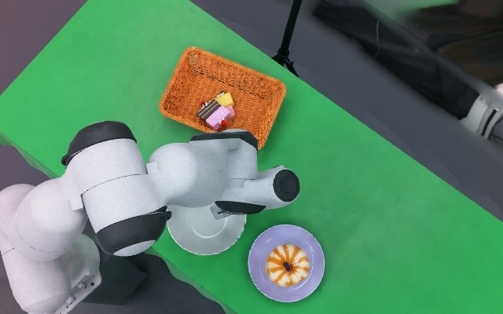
- How wide should I open the fingers to get around the orange striped bread at <273, 261>?
a. 0.22 m b. 0.11 m
- b
- Next: the black stand or the orange striped bread at <273, 261>, which is closer to the camera?
a. the black stand b. the orange striped bread
- b
- Distance, the black stand at <296, 4> to the pink brown cake at <212, 112>?
a. 0.42 m b. 0.78 m c. 0.12 m d. 0.22 m
- a
